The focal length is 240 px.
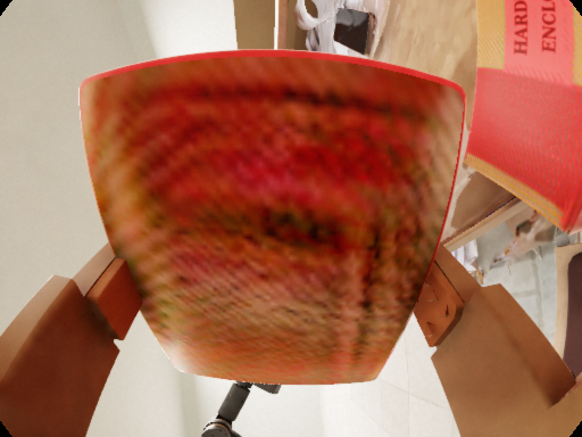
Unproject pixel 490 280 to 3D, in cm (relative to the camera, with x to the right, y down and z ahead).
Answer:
(90.1, 28.0, 81.9)

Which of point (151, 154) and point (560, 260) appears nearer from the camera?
point (151, 154)

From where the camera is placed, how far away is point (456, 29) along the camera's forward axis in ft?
0.478

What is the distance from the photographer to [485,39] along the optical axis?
0.072 meters

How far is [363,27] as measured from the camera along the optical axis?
300 mm

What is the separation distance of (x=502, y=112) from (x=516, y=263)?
40.50 inches

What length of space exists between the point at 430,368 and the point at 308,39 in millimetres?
1848

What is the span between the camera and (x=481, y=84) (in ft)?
0.284

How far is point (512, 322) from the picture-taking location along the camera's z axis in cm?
2.3

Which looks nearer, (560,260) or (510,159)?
(510,159)

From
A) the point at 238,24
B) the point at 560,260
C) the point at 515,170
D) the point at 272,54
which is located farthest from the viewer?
the point at 238,24

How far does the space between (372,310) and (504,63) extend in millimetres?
128

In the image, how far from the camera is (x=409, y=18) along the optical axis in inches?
8.32

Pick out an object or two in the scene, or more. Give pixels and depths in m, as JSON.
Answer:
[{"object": "red taped box", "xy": [248, 207], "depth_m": 0.037}, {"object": "black phone", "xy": [346, 33], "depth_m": 0.365}]

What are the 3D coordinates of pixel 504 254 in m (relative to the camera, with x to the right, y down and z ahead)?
(0.902, 0.151, 0.747)

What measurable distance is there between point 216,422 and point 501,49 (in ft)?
1.953

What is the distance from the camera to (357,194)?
0.117ft

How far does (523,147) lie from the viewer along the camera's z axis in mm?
70
